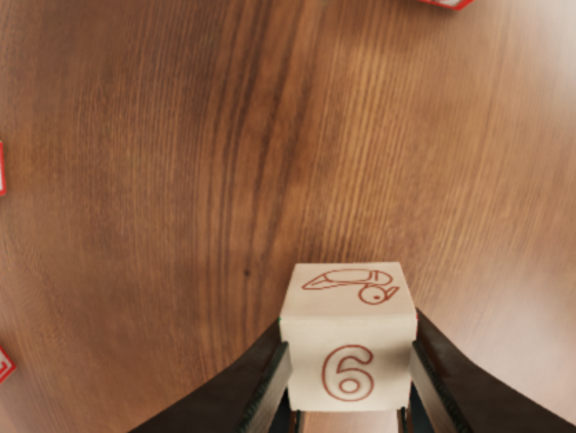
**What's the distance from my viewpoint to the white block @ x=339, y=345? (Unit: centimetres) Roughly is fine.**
7 centimetres

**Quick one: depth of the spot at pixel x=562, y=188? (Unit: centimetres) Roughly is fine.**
12 centimetres

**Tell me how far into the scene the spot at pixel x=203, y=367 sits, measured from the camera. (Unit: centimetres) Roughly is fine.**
17 centimetres

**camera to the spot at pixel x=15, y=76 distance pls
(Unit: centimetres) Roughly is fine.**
14 centimetres

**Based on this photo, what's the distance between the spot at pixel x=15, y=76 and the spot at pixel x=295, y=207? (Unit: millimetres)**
160 millimetres

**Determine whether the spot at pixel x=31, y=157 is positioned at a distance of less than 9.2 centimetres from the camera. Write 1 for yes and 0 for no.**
0

